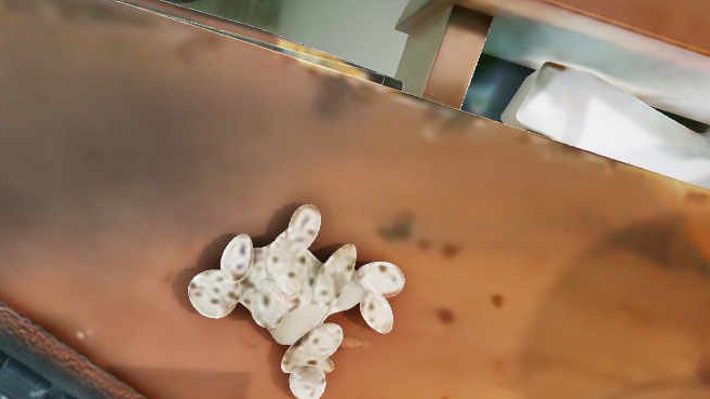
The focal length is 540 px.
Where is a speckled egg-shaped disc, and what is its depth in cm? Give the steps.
Pixel: (305, 387)
Edges: (289, 383), (325, 383)
Size in pixels = 325 - 289 = 36 px
True size ≈ 1.3 cm
Depth = focal length · true size / size in pixels = 540 · 1.3 / 36 = 19.5 cm
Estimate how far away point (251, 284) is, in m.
0.191
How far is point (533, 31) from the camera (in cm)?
22.9
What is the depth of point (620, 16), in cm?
18.6
